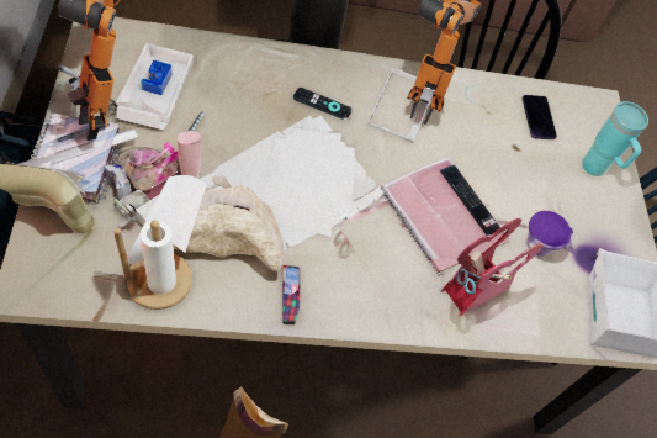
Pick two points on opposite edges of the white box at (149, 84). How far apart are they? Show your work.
Actual span ≈ 13.7 cm
Edge pixels: (129, 76), (178, 97)
Span in the image = sqrt((178 - 129)^2 + (97 - 76)^2) = 53 px
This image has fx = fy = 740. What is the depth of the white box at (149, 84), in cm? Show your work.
Depth = focal length * actual span / span in the image = 740 * 13.7 / 53 = 191.3 cm
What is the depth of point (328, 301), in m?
1.721
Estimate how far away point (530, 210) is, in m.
1.985
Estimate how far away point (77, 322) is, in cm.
158.6
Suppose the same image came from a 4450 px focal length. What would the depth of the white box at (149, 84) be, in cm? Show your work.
Depth = focal length * actual span / span in the image = 4450 * 13.7 / 53 = 1150.3 cm
